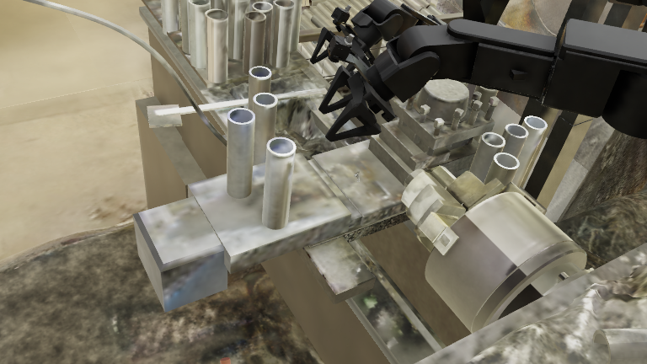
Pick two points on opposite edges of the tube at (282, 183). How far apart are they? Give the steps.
Physical size ≈ 4.5 cm
Edges: (264, 182), (292, 184)
Size in pixels = √((292 - 264)² + (184 - 182)²) = 28 px
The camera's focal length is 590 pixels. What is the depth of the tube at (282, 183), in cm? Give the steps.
Distance = focal length · physical size / size in pixels = 590 · 4.5 / 28 = 94.8 cm
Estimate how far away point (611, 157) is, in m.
2.36
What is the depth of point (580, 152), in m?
2.35
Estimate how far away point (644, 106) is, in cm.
75.3
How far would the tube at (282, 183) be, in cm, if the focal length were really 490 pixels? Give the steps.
Distance = focal length · physical size / size in pixels = 490 · 4.5 / 28 = 78.8 cm
